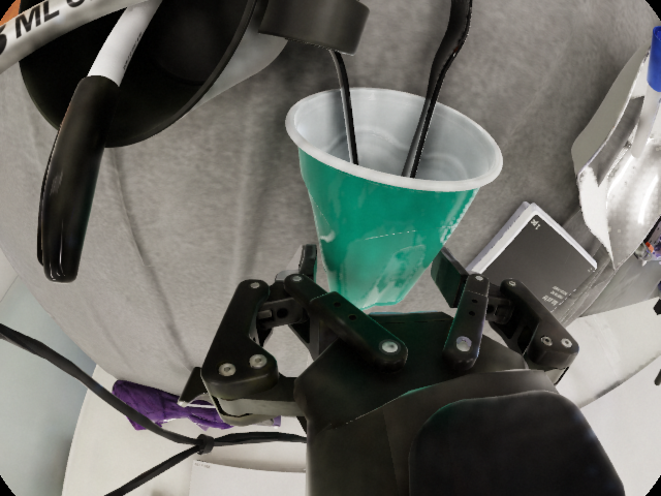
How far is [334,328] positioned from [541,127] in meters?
0.20

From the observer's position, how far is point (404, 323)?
0.324 ft

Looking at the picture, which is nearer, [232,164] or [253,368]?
[253,368]

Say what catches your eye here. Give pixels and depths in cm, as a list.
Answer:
- black plastic utensil (447, 51): 11.2 cm

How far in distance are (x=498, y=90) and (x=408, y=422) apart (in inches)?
7.48

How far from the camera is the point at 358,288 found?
0.489 feet

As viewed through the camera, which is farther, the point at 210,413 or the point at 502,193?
the point at 210,413

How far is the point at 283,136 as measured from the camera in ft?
0.53

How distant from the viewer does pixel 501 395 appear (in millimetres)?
40

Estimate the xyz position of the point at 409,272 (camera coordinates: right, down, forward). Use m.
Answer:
(0.042, 0.013, 0.142)

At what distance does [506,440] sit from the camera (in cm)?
2.7

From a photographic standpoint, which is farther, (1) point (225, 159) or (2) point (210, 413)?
(2) point (210, 413)

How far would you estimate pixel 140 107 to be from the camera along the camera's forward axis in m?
0.07

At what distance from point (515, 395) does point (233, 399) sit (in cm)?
7.4

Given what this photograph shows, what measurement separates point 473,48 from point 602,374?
48.83 inches

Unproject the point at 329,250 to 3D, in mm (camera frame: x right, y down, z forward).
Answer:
(0, 1, 134)

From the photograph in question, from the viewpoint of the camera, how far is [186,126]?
150mm

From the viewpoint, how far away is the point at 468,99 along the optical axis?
0.14 meters
